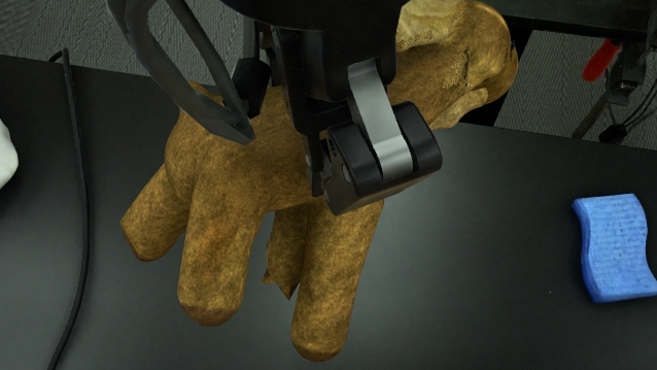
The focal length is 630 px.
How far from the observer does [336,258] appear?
28.2cm

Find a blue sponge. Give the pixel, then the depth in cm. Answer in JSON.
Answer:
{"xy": [609, 239], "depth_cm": 65.7}

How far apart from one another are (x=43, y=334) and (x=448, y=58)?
54.4cm

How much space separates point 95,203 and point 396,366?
1.224 feet

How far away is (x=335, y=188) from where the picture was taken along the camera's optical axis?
202 millimetres

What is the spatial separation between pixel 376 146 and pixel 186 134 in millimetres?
111

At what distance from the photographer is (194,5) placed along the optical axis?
5.615ft

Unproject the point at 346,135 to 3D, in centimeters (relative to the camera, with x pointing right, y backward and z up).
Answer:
(0.5, -17.8, 1.4)

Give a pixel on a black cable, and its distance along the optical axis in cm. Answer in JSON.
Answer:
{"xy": [69, 88], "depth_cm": 74.1}

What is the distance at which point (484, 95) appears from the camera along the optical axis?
31.7cm

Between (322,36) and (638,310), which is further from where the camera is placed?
(638,310)

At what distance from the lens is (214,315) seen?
0.253 m

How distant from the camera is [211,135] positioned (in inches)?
10.09

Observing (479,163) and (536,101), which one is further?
(536,101)

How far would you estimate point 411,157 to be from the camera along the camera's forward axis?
176mm

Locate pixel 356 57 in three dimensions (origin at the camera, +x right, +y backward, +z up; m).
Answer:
(0.008, -0.171, 0.034)

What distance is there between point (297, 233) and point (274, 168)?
6.1cm

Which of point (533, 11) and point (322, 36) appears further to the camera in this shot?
point (533, 11)

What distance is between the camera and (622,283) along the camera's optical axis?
25.03 inches
